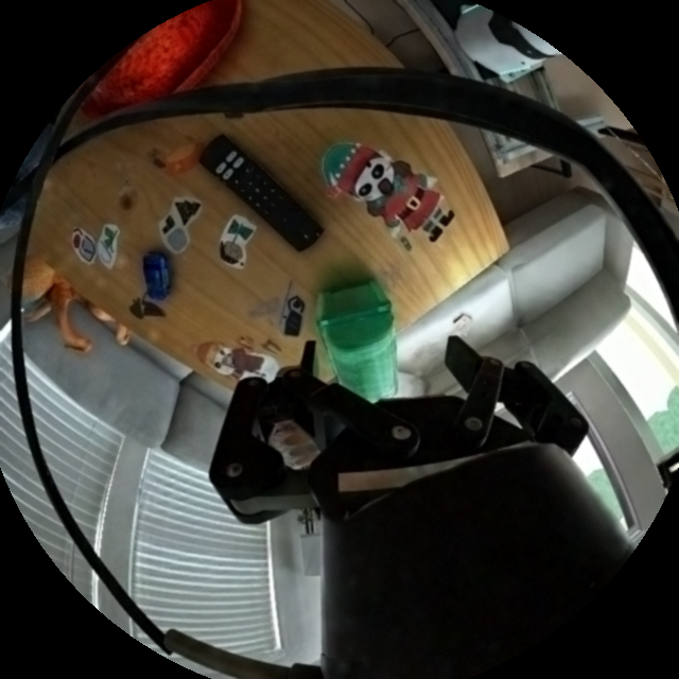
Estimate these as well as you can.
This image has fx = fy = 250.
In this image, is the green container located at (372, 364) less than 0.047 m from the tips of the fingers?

no

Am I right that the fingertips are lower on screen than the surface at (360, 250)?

Yes.

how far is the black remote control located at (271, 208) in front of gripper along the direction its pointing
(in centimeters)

Roughly 10.1 cm ahead of the tips.

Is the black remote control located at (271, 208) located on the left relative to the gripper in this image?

yes

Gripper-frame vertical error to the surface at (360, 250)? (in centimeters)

Move the gripper 5.4 cm up.

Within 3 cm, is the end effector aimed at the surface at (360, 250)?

no

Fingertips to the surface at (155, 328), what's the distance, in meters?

approx 0.335 m

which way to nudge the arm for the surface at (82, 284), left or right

Left, judging by the image.

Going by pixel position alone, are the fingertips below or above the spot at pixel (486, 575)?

In the 2D image, the fingertips are above the spot at pixel (486, 575).

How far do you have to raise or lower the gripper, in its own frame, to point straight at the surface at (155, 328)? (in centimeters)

Move the gripper 3.6 cm down.

